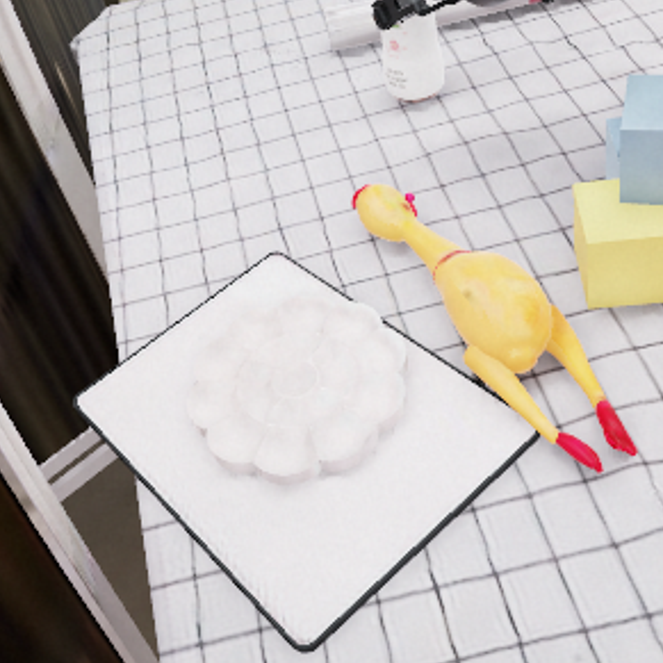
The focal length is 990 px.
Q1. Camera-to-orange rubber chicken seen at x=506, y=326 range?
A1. Around 730 millimeters.

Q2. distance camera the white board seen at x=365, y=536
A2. The white board seen at x=365, y=536 sits about 694 millimeters away.

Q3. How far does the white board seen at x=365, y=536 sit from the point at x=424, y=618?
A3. Somewhere around 68 millimeters.

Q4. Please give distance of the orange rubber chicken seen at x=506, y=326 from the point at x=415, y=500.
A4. They're about 140 millimeters apart.

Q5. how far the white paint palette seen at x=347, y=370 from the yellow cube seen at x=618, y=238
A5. The distance is about 226 millimeters.

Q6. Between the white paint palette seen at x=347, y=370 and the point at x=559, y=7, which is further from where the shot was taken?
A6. The point at x=559, y=7 sits farther back.

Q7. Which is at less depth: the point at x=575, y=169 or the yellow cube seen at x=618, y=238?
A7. The yellow cube seen at x=618, y=238 is closer.

